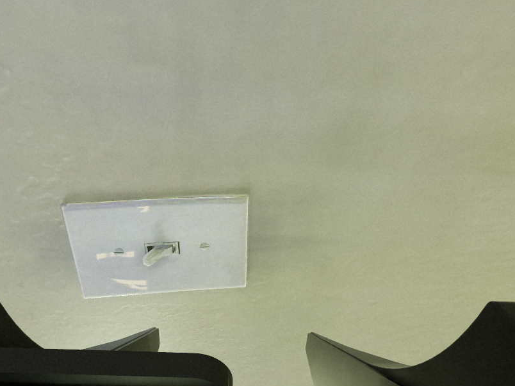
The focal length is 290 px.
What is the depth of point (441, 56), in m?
0.182
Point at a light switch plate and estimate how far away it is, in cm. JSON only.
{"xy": [104, 257], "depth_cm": 20.6}
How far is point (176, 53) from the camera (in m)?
0.166
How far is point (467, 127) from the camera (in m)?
0.202
